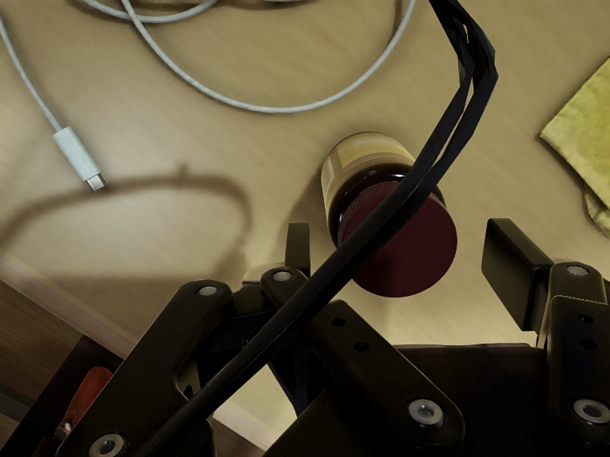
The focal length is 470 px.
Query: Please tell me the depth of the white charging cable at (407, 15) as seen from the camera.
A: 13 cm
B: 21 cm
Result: B
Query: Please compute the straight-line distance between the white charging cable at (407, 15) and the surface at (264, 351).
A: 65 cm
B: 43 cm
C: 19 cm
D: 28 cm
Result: C
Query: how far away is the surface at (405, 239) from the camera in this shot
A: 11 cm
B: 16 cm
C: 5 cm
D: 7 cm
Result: B
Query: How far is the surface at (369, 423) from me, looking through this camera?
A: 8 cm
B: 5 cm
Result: A
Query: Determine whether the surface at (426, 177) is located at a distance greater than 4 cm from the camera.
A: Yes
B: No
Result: A
